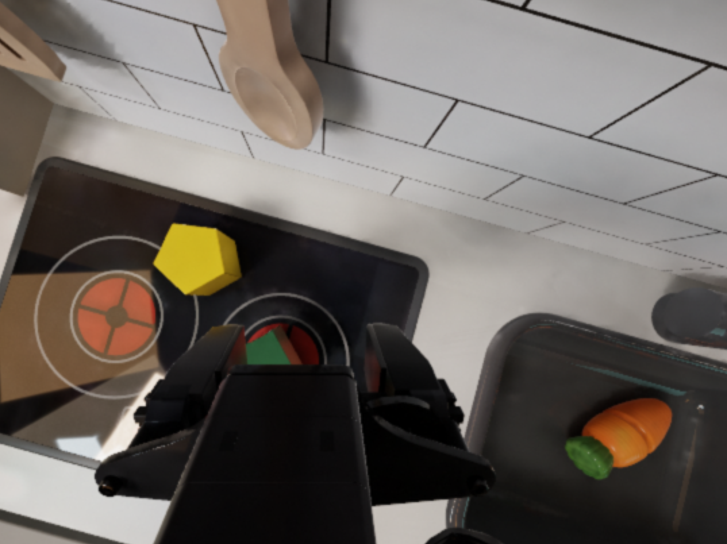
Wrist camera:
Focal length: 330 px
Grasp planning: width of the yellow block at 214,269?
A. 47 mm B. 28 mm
A
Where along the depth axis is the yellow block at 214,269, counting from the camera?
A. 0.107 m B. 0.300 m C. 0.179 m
C
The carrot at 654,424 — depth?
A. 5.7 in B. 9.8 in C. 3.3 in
B
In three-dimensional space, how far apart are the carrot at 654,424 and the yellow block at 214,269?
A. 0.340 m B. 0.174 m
A
